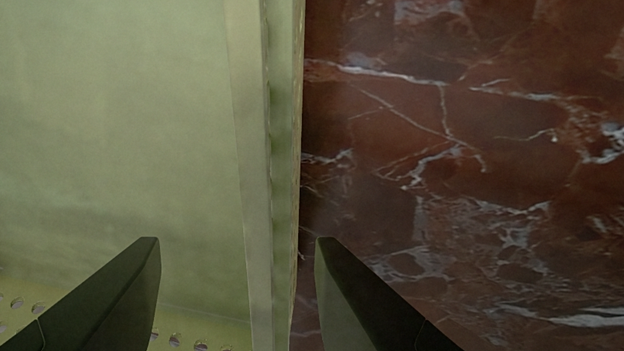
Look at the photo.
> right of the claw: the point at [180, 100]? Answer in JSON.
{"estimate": false}
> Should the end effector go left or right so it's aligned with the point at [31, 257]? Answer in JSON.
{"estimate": "left"}
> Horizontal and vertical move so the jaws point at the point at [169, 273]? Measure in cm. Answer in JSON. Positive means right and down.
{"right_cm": -4.2, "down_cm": 9.9}
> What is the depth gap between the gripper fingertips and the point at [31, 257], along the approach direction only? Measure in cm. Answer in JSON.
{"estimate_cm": 14.4}
